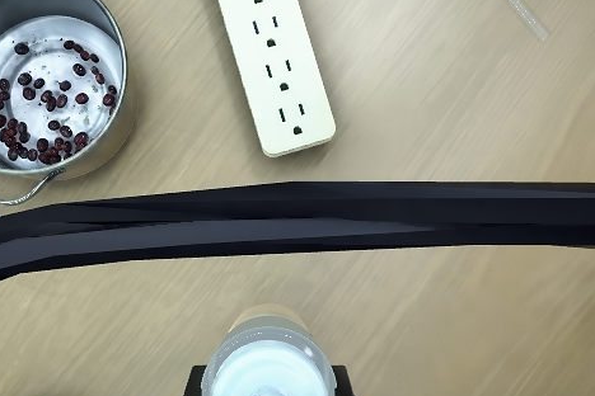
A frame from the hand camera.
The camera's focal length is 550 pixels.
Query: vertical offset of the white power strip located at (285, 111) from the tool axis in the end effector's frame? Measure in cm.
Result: up: 10.9 centimetres
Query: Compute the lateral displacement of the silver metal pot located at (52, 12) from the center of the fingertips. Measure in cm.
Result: left: 14.3 centimetres
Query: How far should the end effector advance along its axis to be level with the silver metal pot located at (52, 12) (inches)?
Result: roughly 7.3 inches
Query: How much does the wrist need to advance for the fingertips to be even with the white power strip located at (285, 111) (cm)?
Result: roughly 15.5 centimetres
